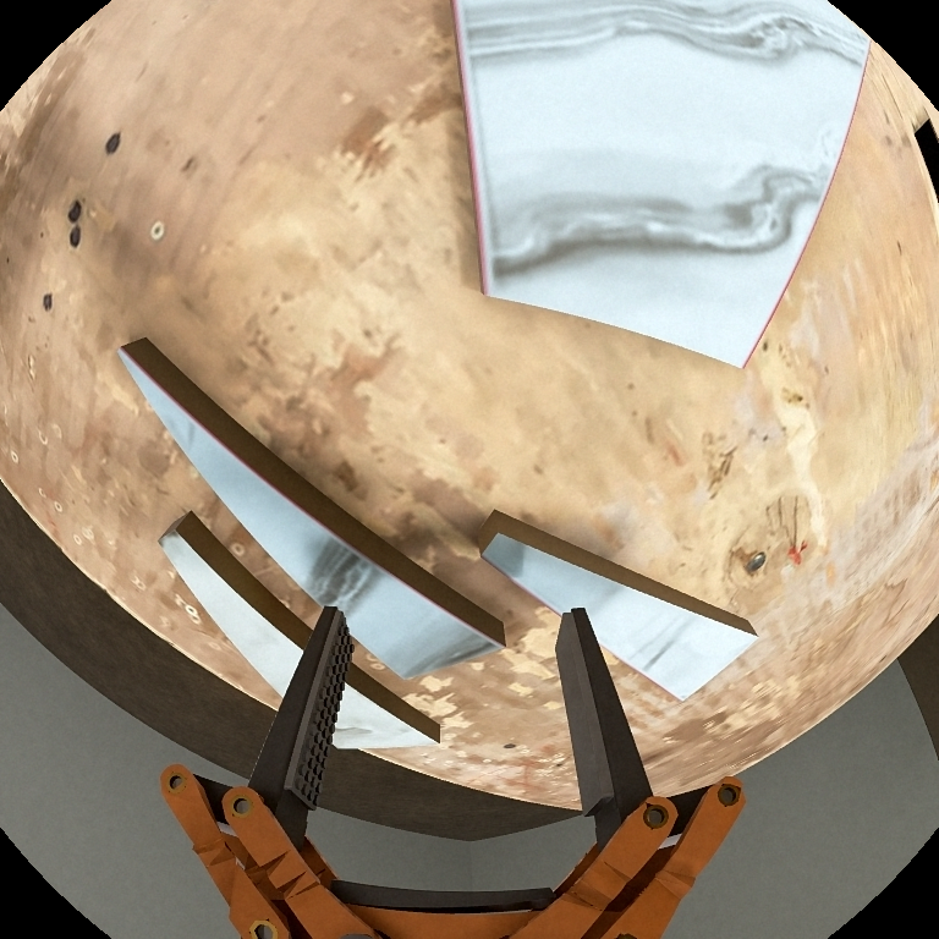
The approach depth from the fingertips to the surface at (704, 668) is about 32mm.
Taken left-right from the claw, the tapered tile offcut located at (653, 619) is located 100mm to the right.
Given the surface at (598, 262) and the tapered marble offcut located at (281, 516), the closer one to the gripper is the tapered marble offcut located at (281, 516).
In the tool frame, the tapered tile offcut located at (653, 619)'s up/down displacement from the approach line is 46mm down.
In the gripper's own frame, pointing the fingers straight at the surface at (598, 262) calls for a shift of 44mm to the right and 113mm up.
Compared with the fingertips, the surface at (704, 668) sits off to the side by 161mm to the right.
